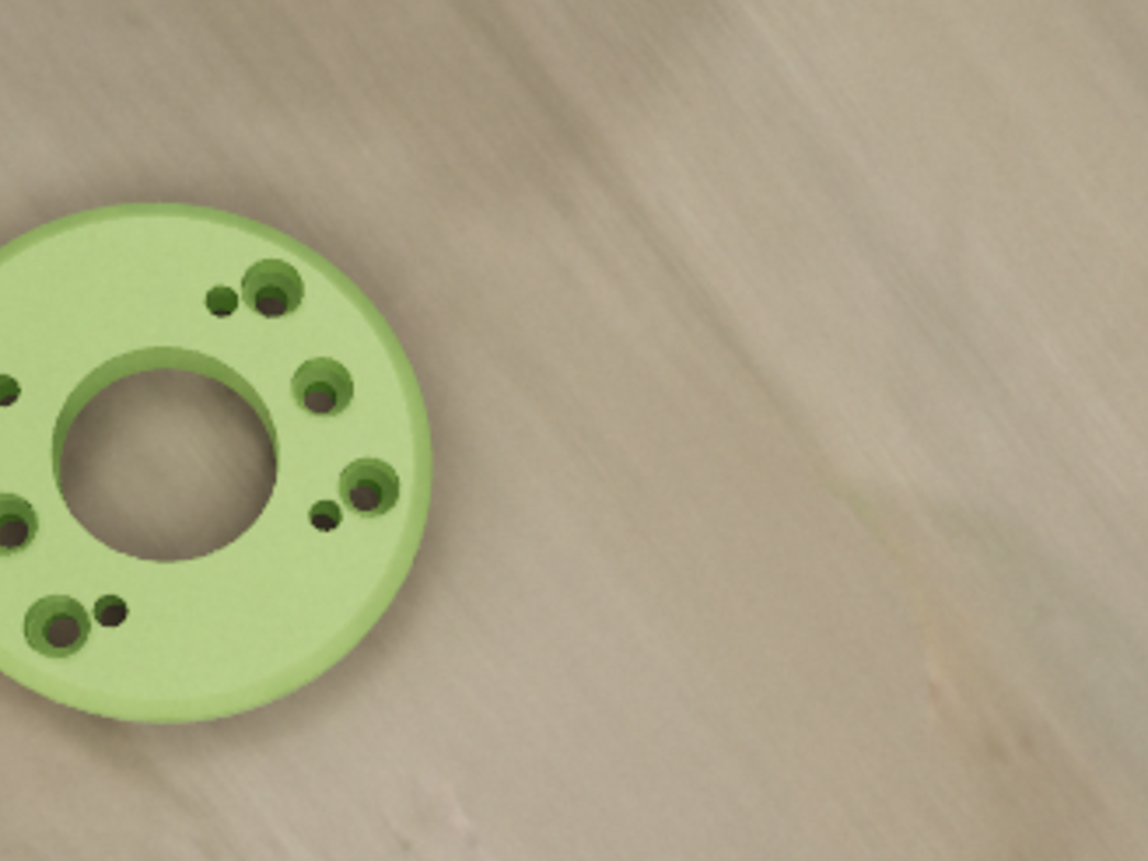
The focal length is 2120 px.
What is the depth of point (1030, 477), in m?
0.427
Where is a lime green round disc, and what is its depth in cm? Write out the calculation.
Pixel: (264, 614)
Edge pixels: (159, 203), (159, 724)
Span in the image = 724 - 203 = 521 px
Physical span ~ 9.0 cm
Distance from the camera = focal length * physical span / span in the image = 2120 * 9.0 / 521 = 36.6 cm
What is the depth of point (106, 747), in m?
0.375
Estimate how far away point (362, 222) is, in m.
0.395
